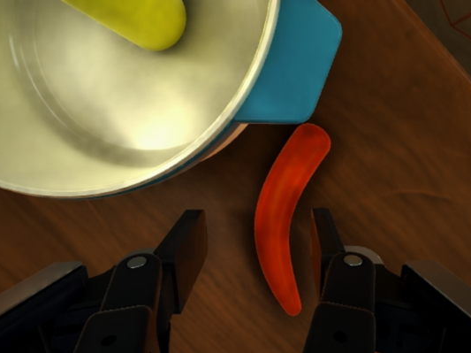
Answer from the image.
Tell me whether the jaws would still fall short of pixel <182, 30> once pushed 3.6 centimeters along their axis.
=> no
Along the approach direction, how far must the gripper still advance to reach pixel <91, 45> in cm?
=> 2.8
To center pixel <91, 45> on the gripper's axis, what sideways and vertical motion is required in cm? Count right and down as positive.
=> -7.3, -7.3
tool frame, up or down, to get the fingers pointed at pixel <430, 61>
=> up
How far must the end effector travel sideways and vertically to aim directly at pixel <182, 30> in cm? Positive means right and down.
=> -3.2, -7.9
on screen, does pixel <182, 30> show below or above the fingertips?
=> above
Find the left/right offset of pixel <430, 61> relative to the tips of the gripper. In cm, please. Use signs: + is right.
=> 7.4
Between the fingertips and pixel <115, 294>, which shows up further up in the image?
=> the fingertips
